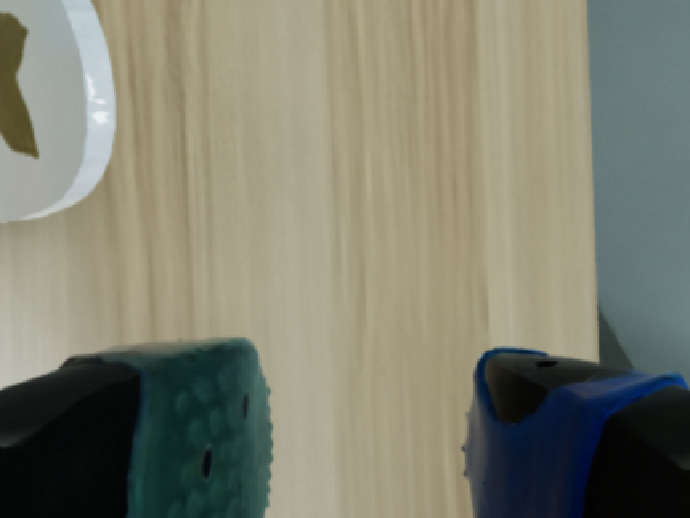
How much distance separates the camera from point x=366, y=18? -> Maybe 34.1 centimetres.
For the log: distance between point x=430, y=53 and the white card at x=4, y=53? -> They're about 19.0 centimetres apart.
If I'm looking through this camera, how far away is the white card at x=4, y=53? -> Somewhere near 20.9 centimetres.
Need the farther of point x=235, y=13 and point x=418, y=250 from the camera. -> That would be point x=418, y=250.
